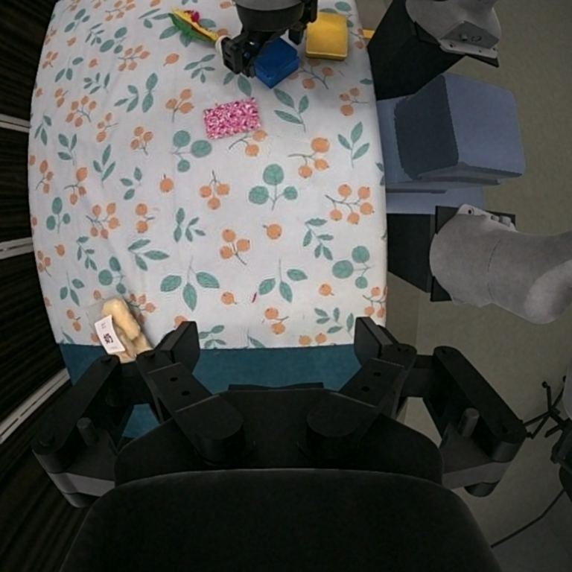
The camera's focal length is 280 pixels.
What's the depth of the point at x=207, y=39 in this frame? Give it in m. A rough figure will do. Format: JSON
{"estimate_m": 0.32}
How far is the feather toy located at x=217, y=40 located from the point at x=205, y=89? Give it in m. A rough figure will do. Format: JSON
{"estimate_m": 0.09}
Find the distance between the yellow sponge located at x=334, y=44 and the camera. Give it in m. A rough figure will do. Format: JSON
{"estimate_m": 0.32}
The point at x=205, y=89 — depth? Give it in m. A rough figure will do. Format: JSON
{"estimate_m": 0.36}
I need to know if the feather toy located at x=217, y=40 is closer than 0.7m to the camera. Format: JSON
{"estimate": true}
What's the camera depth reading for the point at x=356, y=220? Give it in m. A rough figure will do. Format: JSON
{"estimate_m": 0.42}
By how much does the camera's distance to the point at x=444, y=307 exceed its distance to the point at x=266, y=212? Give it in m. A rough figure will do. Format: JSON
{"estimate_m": 0.83}
